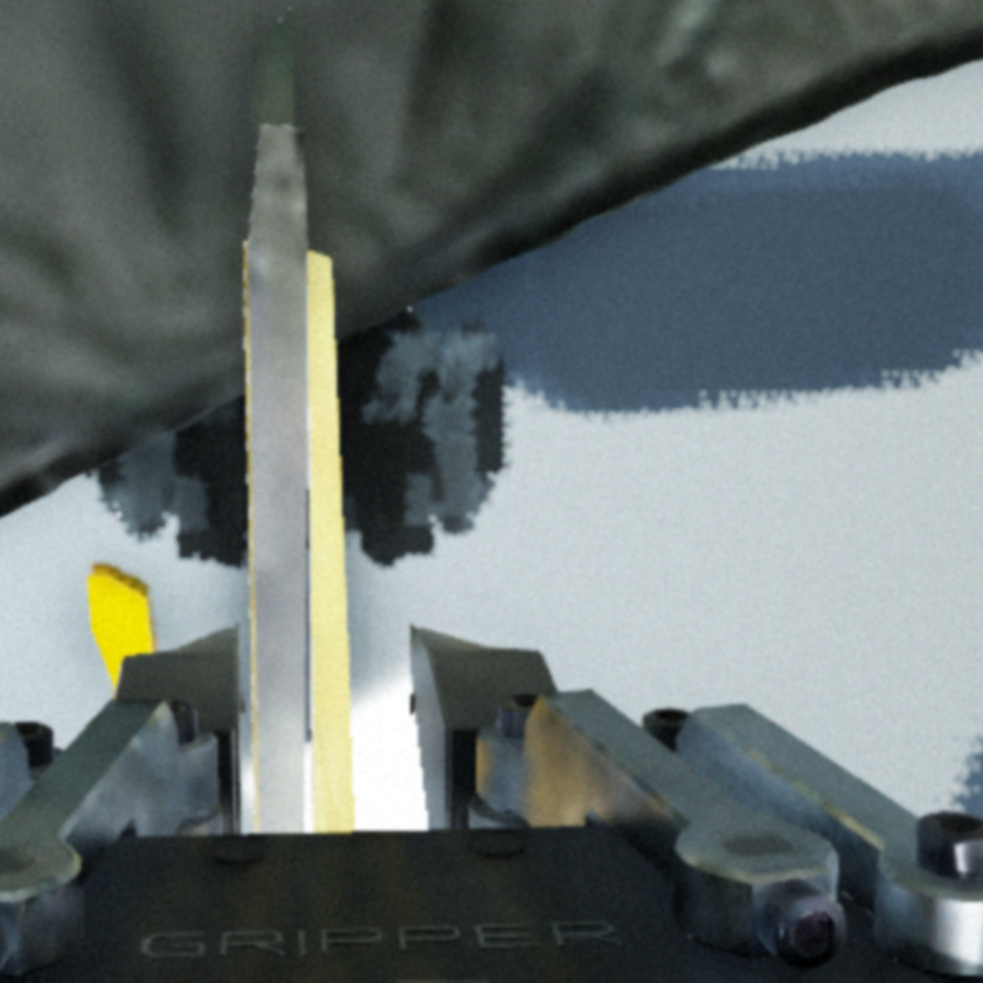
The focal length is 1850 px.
Along whichever side is longest, how long is the yellow grey utility knife (inches)? Leave out the unit.
4
Would the yellow grey utility knife make it through a 1 inch-wide passage? Reply YES or NO.
YES
